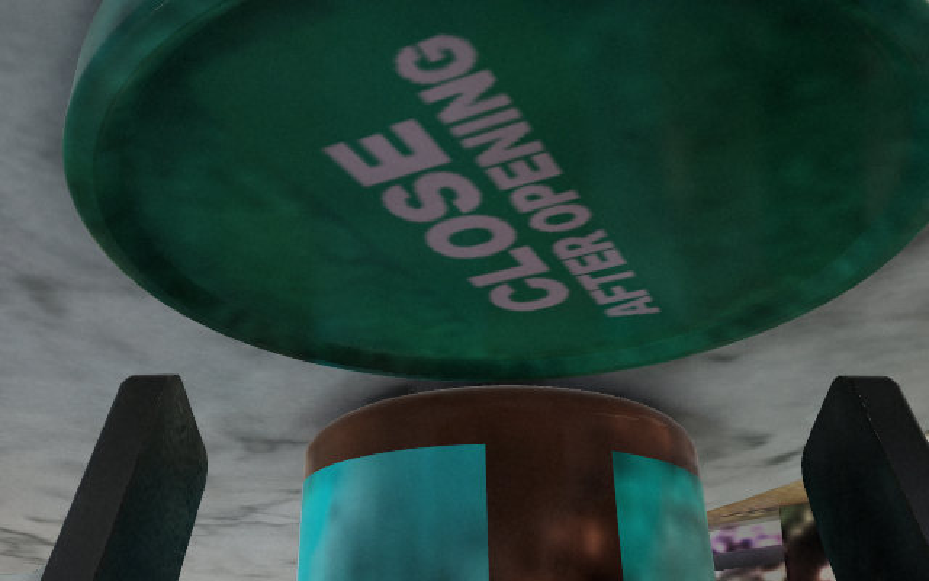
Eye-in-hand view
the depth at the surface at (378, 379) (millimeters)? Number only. 150
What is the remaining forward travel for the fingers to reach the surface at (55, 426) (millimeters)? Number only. 22
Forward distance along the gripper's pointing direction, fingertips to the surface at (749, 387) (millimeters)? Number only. 16
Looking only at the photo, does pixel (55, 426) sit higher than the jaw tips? no
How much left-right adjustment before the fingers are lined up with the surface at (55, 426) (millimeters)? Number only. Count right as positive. -88
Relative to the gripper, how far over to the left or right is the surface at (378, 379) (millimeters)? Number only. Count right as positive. -21
